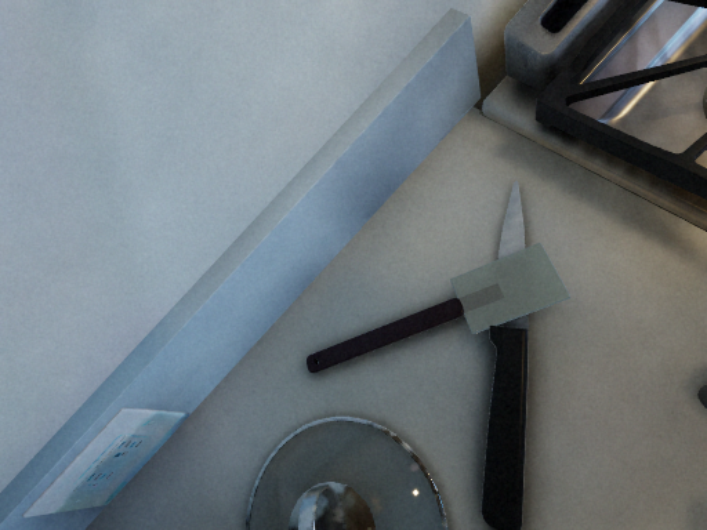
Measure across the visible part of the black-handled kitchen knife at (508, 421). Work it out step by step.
Physical span ≈ 2.6 cm
Edges: (489, 421), (525, 422)
Span in pixels = sqrt((525 - 489)^2 + (422 - 421)^2) = 36 px
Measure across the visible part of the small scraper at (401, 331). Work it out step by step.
Physical span ≈ 23.4 cm
Edges: (308, 369), (556, 269)
Span in pixels = sqrt((556 - 308)^2 + (369 - 269)^2) = 267 px
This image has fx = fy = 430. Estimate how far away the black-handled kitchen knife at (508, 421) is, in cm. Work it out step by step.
Depth = focal length * physical span / span in pixels = 430 * 2.6 / 36 = 31.1 cm
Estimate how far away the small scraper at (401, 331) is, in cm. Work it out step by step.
Depth = focal length * physical span / span in pixels = 430 * 23.4 / 267 = 37.7 cm
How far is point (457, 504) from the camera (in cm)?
33.3
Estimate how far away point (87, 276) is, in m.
0.30
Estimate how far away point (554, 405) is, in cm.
33.4
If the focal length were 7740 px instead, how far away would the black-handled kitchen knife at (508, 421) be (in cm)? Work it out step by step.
Depth = focal length * physical span / span in pixels = 7740 * 2.6 / 36 = 559.0 cm
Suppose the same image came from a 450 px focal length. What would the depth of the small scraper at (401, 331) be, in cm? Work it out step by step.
Depth = focal length * physical span / span in pixels = 450 * 23.4 / 267 = 39.4 cm
